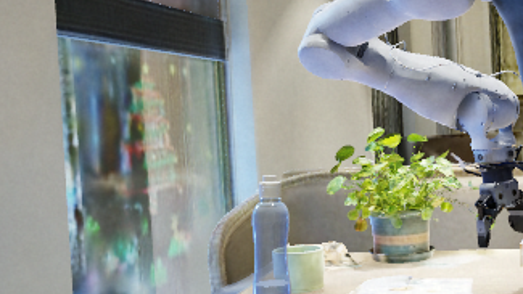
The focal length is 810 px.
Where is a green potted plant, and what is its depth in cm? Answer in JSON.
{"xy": [395, 191], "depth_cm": 184.6}
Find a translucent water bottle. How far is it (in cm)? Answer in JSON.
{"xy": [267, 285], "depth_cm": 146.0}
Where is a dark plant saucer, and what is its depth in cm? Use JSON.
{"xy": [396, 257], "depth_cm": 182.5}
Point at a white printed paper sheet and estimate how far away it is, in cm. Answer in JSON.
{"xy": [452, 285], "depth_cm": 156.7}
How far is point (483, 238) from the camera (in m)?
1.45
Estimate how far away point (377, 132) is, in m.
1.92
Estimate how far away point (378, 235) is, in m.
1.86
